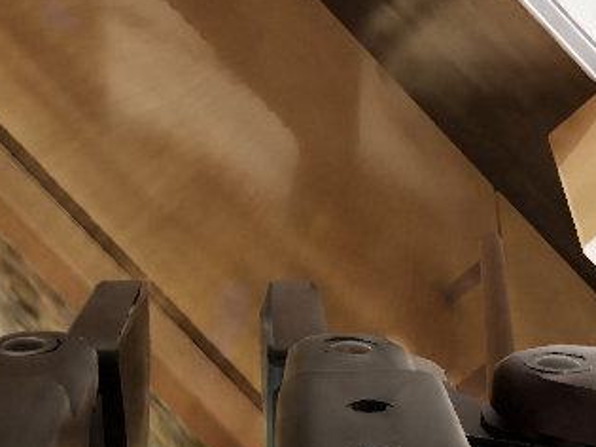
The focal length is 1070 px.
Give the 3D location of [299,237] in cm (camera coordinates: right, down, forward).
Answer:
(0.1, 0.6, 42.2)

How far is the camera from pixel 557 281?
2.703 ft

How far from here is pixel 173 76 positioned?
44.1 centimetres

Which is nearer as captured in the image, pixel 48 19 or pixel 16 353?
pixel 16 353

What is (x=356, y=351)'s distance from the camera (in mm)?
99

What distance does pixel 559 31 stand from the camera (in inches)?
9.75

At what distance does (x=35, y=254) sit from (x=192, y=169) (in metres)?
0.126

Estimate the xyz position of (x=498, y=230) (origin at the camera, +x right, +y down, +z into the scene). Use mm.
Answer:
(148, 5, 800)

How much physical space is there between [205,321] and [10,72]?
0.313ft

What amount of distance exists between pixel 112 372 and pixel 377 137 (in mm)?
581

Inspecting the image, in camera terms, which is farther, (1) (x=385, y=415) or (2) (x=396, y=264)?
(2) (x=396, y=264)

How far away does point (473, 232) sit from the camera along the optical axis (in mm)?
709

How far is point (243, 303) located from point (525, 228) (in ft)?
1.934

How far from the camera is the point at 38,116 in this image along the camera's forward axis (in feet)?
1.026

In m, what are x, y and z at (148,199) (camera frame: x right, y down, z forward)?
(-0.047, -0.007, 0.333)

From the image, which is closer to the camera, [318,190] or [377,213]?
[318,190]

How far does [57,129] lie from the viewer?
12.47 inches

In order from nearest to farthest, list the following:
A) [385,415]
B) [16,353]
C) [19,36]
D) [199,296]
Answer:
[385,415]
[16,353]
[199,296]
[19,36]

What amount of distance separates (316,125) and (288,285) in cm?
44.0

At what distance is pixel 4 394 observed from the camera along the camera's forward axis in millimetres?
73

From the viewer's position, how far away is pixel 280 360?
10.9 cm

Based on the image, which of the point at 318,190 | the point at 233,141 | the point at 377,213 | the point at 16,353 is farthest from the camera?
the point at 377,213

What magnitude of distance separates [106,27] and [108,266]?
16.0 centimetres
